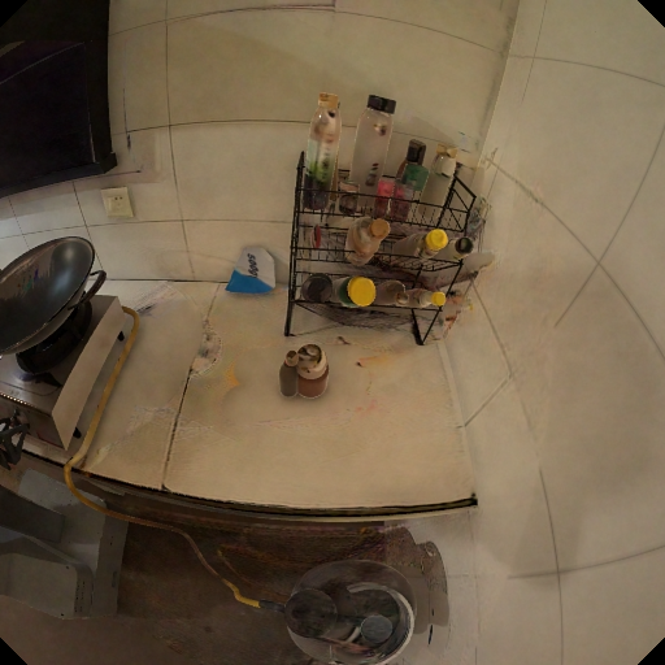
Operator: Looking at this photo, what's the depth of the steel gas stove at (70, 382)?
Robot: approx. 467 mm
Operator: What distance is the grey gas cylinder at (383, 608) from the camera at?
Robot: approx. 499 mm
Operator: please estimate depth for the green spice jar at (417, 173)
Robot: approx. 495 mm
